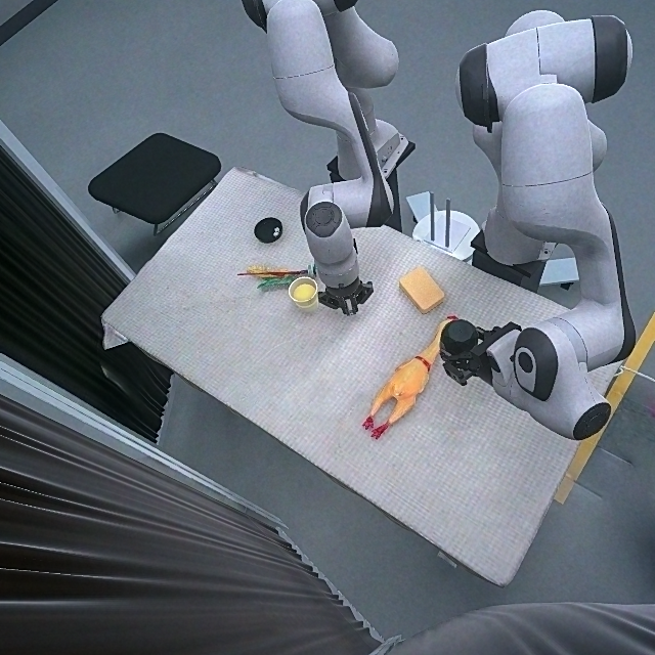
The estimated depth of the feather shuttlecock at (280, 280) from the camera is 1.36 metres.
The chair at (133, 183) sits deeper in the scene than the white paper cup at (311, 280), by 0.77 metres.
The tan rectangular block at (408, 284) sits 1.28 metres from the camera.
